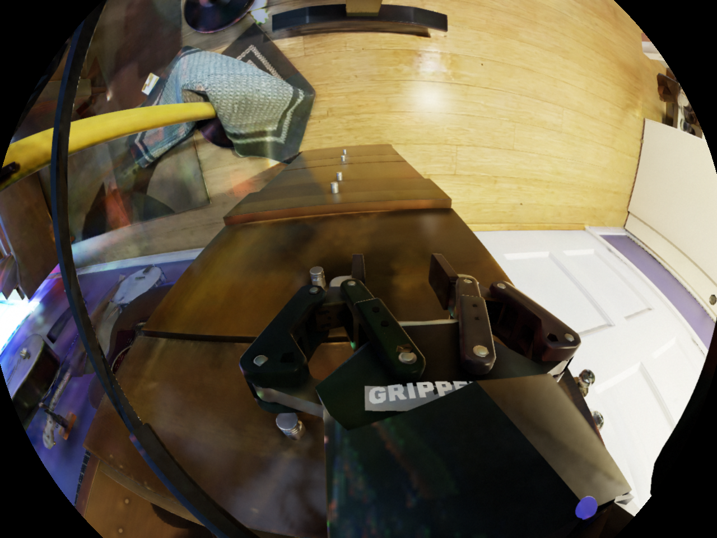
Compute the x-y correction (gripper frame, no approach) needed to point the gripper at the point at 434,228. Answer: right 6.8 centimeters; down 1.4 centimeters
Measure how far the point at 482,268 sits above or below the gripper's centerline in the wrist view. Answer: down 2.5 centimeters
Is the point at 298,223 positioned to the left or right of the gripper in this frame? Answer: left
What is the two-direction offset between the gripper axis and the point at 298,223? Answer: left 10.5 centimeters; down 2.0 centimeters
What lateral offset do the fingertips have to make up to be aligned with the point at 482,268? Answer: right 9.3 centimeters
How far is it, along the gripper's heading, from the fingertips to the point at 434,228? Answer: 13.3 centimeters
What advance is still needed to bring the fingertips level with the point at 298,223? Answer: 17.3 centimeters
